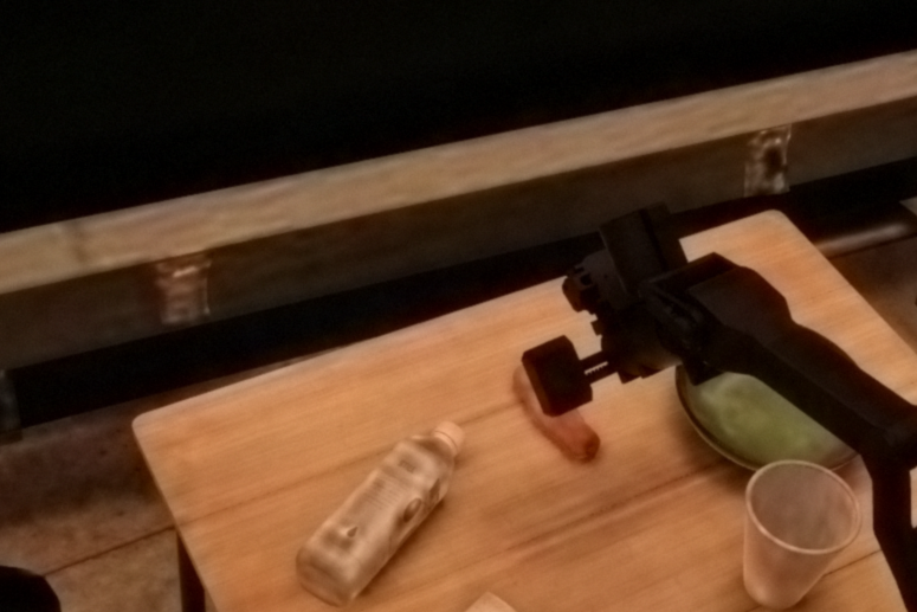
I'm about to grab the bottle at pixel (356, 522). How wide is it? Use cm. 7
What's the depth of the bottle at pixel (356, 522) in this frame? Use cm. 125
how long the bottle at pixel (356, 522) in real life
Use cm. 20
